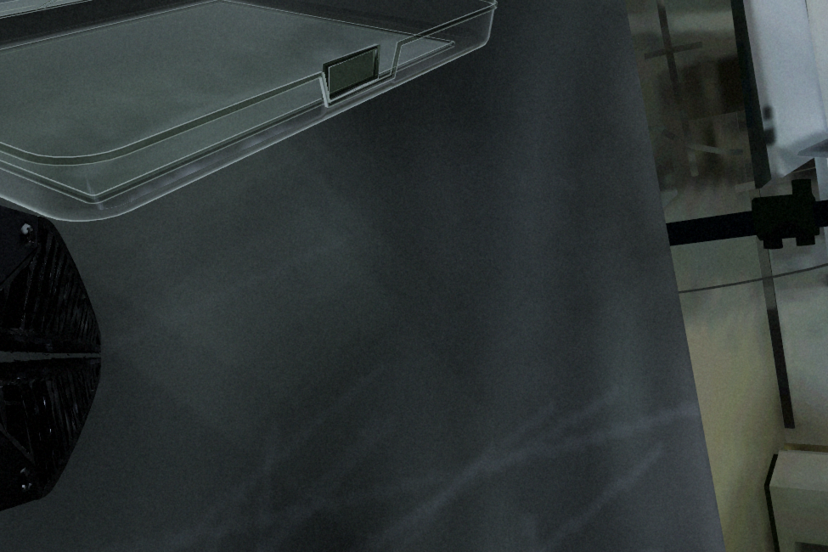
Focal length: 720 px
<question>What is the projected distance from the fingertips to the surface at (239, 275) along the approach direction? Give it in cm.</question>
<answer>13.5cm</answer>
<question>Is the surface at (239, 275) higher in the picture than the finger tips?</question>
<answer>yes</answer>
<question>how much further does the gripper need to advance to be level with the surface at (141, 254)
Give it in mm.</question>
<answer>92mm</answer>
